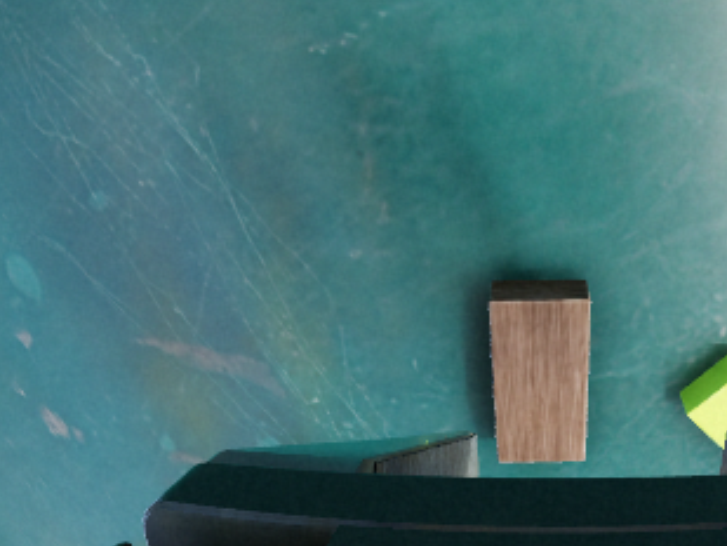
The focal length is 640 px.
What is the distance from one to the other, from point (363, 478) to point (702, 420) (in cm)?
15.8

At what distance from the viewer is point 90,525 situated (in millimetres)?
285

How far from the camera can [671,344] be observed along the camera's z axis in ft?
0.592

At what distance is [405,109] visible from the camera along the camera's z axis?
0.565ft

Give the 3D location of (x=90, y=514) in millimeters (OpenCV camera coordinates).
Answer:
(-138, 109, 280)

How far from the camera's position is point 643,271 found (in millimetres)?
174

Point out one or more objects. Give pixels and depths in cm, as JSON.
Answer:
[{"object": "dark brown wood block", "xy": [530, 401], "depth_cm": 18.3}]

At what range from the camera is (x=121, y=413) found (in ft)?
0.803

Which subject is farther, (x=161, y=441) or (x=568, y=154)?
(x=161, y=441)

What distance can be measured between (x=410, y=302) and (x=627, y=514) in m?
0.151

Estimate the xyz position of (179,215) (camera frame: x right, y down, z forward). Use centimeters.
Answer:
(-6.0, -1.8, 20.2)

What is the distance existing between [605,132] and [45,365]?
22.7cm

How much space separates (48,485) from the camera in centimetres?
28.0

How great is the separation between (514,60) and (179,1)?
0.323ft

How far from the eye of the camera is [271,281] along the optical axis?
0.668 ft

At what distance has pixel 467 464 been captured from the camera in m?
0.107
